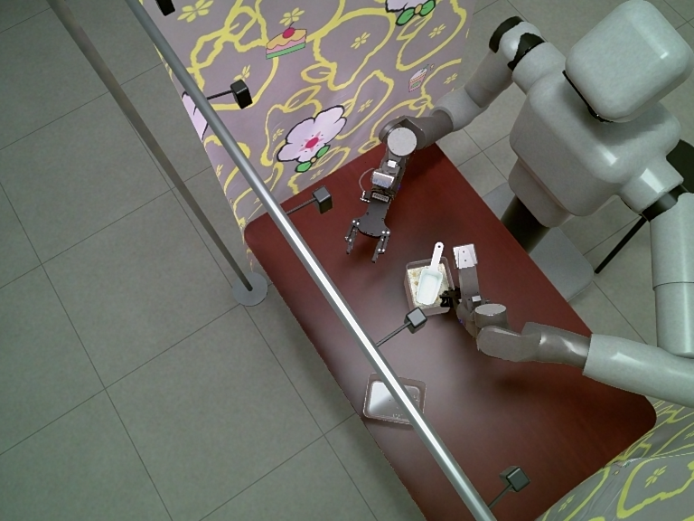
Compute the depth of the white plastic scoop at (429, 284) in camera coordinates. Roughly 1.36 m.
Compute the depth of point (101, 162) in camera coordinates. Roughly 2.45 m.
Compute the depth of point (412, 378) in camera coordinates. Roughly 1.39 m.
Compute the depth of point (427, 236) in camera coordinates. Roughly 1.51 m.
